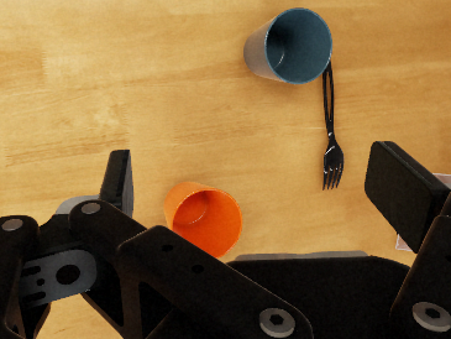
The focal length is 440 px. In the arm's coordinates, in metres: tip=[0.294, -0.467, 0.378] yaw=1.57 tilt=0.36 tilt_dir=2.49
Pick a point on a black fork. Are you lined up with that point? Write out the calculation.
Black fork: at (336, 157)
Going straight down, the gripper lands at: (128, 111)
Gap right in the picture ≈ 0.255 m
Gap up in the picture ≈ -0.069 m
Picture right, in the arm's axes = (cos(yaw), sin(yaw)) = (cos(1.57), sin(1.57)) = (0.001, 1.000)
Picture up, in the arm's axes = (-sin(yaw), cos(yaw)) = (-1.000, 0.001)
Move = gap right * picture right + gap up * picture up = 0.255 * (0.001, 1.000) + (-0.069) * (-1.000, 0.001) = (0.069, 0.255) m
Goal = tip + move = (0.294, -0.467) + (0.069, 0.255) = (0.363, -0.212) m
Length of the move = sqrt(0.069^2 + 0.255^2) = 0.264 m
Lined up (within 0.02 m)? 0.264 >= 0.02, so no
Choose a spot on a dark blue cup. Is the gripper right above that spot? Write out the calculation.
Dark blue cup: at (304, 45)
Going straight down, the gripper lands at: (128, 111)
Gap right in the picture ≈ 0.196 m
Gap up in the picture ≈ 0.067 m
Picture right, in the arm's axes = (cos(yaw), sin(yaw)) = (cos(1.57), sin(1.57)) = (0.001, 1.000)
Picture up, in the arm's axes = (-sin(yaw), cos(yaw)) = (-1.000, 0.001)
Move = gap right * picture right + gap up * picture up = 0.196 * (0.001, 1.000) + 0.067 * (-1.000, 0.001) = (-0.067, 0.196) m
Goal = tip + move = (0.294, -0.467) + (-0.067, 0.196) = (0.227, -0.271) m
Length of the move = sqrt((-0.067)^2 + 0.196^2) = 0.207 m
Lined up (within 0.02 m)? 0.207 >= 0.02, so no
